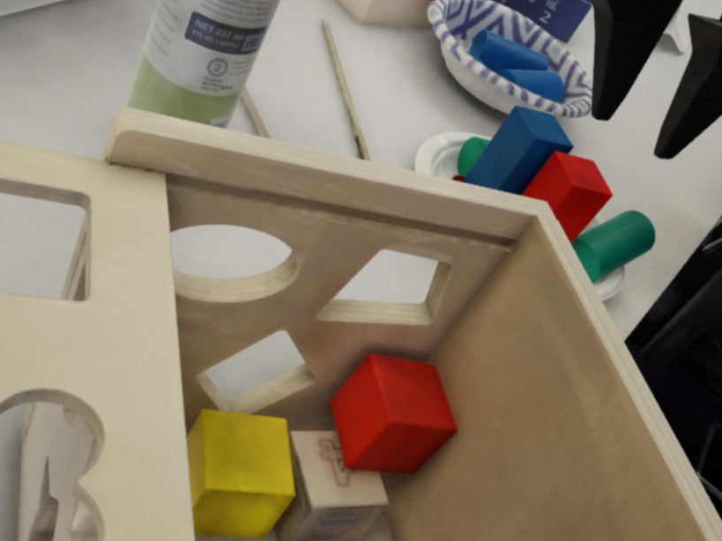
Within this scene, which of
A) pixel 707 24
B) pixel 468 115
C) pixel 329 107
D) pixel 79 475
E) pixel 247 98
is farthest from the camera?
pixel 468 115

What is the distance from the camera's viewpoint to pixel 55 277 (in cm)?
34.6

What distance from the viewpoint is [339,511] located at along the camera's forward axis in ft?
0.906

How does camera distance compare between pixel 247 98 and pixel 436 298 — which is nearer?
pixel 436 298

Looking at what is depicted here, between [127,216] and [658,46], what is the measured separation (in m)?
0.889

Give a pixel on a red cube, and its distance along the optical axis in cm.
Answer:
(369, 414), 27.7 cm

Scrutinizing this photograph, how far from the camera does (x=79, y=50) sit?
0.463 meters

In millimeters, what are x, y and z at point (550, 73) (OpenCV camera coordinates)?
(150, -156, 653)

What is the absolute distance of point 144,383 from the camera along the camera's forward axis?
0.548 ft

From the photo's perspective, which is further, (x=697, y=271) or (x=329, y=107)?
(x=697, y=271)

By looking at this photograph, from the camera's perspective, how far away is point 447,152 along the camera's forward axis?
1.757ft

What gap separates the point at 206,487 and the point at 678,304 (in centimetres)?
95.0

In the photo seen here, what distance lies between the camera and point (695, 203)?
0.687 m

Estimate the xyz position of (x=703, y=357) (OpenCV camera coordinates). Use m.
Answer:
(0.509, 0.129, 1.222)

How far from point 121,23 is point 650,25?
30.4cm

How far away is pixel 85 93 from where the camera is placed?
0.439 meters

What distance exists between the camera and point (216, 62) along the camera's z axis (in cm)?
37.4

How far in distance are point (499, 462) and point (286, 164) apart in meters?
0.116
